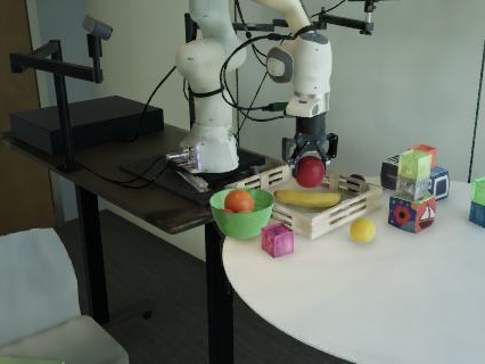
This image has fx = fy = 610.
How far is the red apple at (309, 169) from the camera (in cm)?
157.4
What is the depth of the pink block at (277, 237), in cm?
143.5
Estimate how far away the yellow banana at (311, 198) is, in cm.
158.2
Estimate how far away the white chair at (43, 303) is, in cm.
205.5
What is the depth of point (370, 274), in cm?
126.2
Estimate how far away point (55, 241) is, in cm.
212.9
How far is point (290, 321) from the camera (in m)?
1.108
